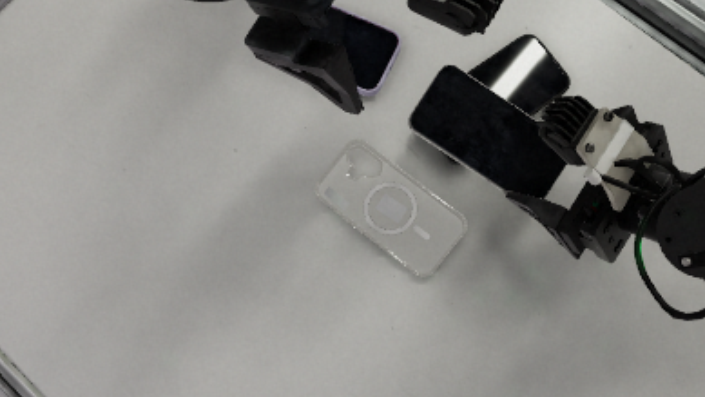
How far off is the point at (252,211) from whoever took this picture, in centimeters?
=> 56.2cm
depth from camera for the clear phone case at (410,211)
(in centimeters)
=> 54.5cm
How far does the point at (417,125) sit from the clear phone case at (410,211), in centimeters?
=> 9.4cm
